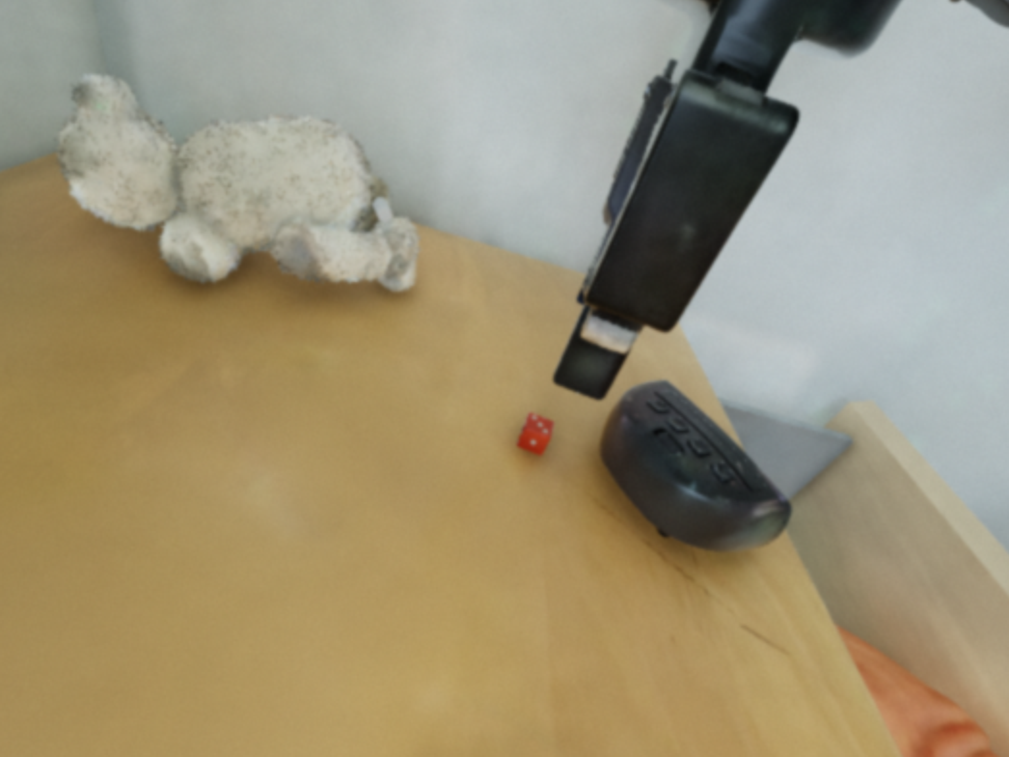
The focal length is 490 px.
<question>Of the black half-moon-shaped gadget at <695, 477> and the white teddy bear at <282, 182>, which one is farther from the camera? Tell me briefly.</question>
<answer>The white teddy bear is further away.</answer>
